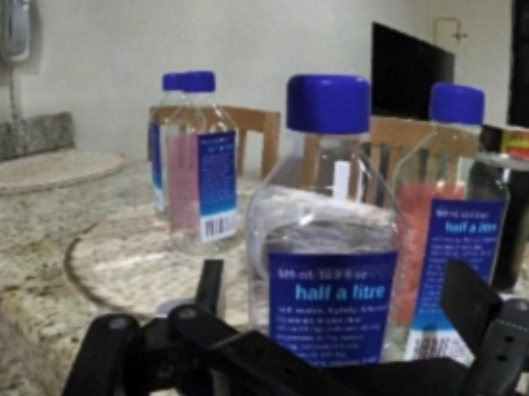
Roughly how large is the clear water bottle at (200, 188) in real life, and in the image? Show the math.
Real span: about 15.6 cm
Edges: (199, 92), (202, 255)
Span in pixels = sqrt((202 - 199)^2 + (255 - 92)^2) = 163 px
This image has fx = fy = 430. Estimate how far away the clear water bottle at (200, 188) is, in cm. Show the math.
Depth = focal length * real span / span in pixels = 430 * 15.6 / 163 = 41.2 cm
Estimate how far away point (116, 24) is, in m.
1.191
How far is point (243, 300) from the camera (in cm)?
34.4
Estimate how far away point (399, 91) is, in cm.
180.3
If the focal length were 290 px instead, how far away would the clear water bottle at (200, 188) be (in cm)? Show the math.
Depth = focal length * real span / span in pixels = 290 * 15.6 / 163 = 27.8 cm
